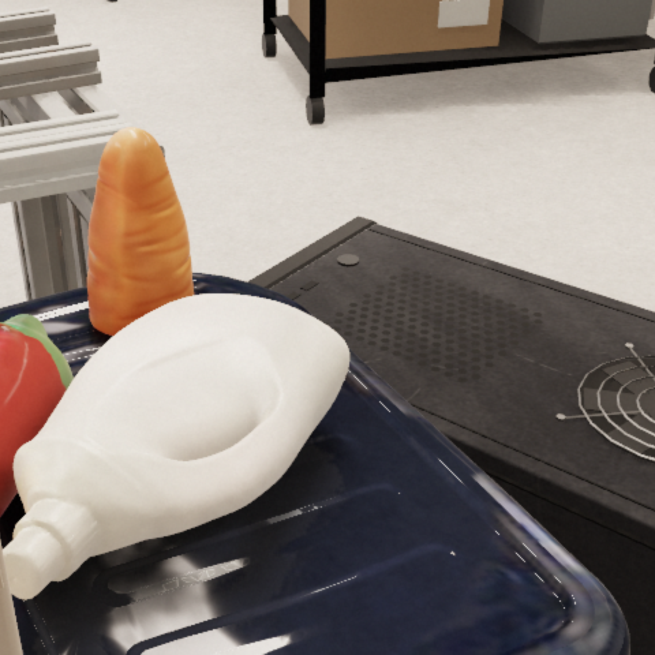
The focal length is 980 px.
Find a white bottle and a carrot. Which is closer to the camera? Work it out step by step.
White bottle: at (182, 459), depth ≈ 19.9 cm
Carrot: at (130, 266), depth ≈ 26.3 cm
Compare the depths: 19.9 < 26.3
Closer to the camera: white bottle
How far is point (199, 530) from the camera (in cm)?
21.2
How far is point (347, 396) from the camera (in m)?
0.25
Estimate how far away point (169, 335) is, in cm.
21.7
